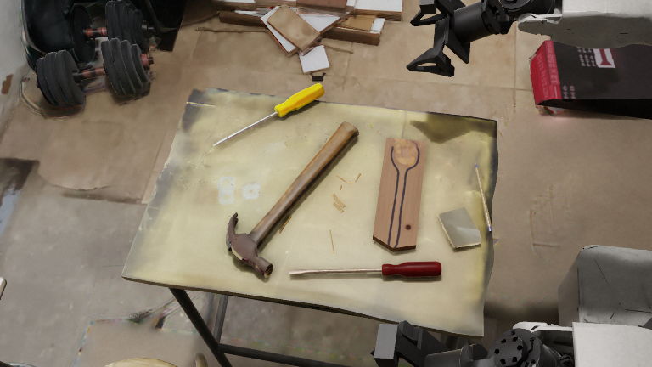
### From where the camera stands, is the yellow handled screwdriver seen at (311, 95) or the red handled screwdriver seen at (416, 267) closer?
The red handled screwdriver.

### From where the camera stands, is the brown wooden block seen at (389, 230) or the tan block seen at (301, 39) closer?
The brown wooden block.

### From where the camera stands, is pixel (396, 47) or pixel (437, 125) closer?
Pixel (437, 125).

